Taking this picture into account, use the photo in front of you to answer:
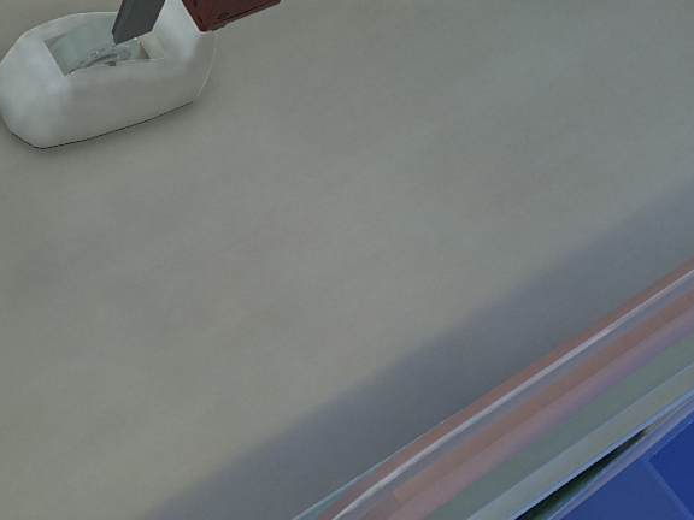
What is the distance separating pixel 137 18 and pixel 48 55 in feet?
0.249

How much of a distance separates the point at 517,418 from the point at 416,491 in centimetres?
5.4

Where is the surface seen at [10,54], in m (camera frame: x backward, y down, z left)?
(-1.162, -0.105, 0.171)

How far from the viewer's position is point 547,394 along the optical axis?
82.7 centimetres

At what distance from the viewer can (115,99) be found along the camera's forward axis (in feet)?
3.834

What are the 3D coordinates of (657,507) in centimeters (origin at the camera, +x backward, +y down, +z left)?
(-86.1, 9.4, -11.7)

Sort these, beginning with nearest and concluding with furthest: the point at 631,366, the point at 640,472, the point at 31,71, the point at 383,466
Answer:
the point at 383,466, the point at 640,472, the point at 631,366, the point at 31,71

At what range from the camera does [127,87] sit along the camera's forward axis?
1.168m

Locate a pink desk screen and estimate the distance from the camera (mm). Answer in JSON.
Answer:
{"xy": [409, 503], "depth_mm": 793}

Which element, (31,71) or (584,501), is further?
(31,71)

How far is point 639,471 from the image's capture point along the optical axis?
0.859 m

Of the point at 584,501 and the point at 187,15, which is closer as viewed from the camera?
the point at 584,501

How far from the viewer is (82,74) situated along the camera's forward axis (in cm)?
114.8

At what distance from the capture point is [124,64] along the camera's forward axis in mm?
1168

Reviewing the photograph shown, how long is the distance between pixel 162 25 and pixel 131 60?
0.035 m

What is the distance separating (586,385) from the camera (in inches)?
34.84

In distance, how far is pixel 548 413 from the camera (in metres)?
0.885
